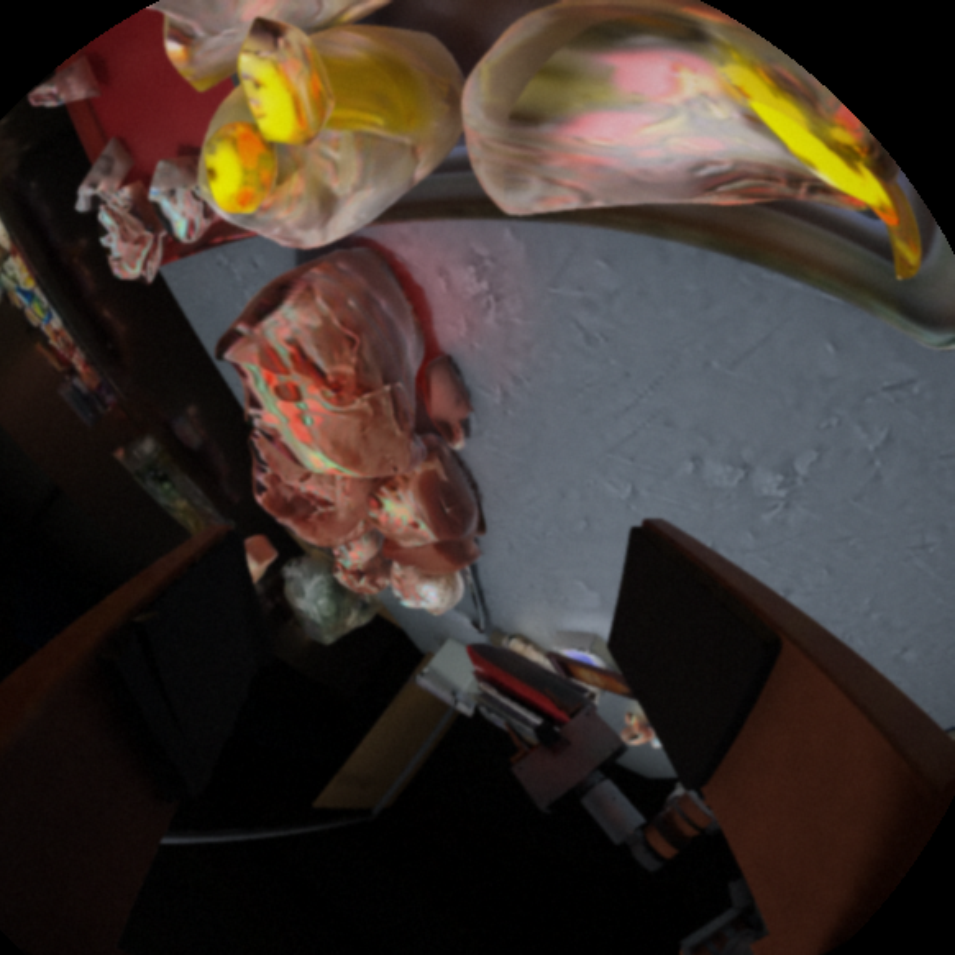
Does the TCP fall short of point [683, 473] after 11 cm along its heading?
yes
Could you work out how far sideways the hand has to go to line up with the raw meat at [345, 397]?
For the raw meat at [345, 397]: 6.1 cm to the left.
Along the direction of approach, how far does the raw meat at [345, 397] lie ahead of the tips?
About 22.3 cm along the axis.
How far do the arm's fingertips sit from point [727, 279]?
It's 21.4 cm.
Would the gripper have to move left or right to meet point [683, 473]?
Right!
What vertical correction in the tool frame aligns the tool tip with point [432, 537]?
The up/down offset of point [432, 537] from the tool axis, in the gripper's frame, is 13.6 cm down.
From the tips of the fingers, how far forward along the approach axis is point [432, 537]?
Point [432, 537] is 37.1 cm ahead.
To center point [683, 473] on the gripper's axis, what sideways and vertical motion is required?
The in-plane displacement from the gripper axis to point [683, 473] amounts to 18.4 cm to the right and 1.8 cm down.
